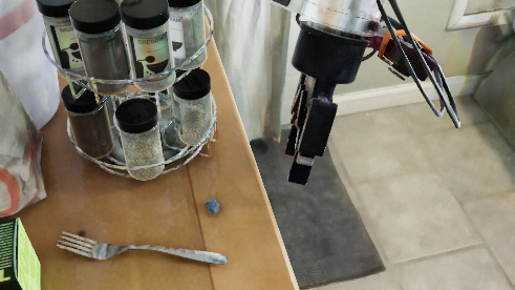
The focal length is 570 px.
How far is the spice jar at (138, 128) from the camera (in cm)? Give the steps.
Real span ≈ 7.7 cm
Edge pixels: (134, 97), (143, 165)
Apparent span = √((143 − 134)² + (165 − 97)²) = 69 px
Distance from the camera = focal length × real span / apparent span = 570 × 7.7 / 69 = 63.6 cm
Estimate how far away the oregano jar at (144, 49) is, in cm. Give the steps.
Real span ≈ 4.2 cm
Edge pixels: (128, 51), (171, 46)
Apparent span = √((171 − 128)² + (51 − 46)²) = 43 px
Distance from the camera = focal length × real span / apparent span = 570 × 4.2 / 43 = 55.7 cm
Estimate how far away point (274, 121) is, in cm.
179.6
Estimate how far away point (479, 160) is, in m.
1.960
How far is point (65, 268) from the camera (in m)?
0.596
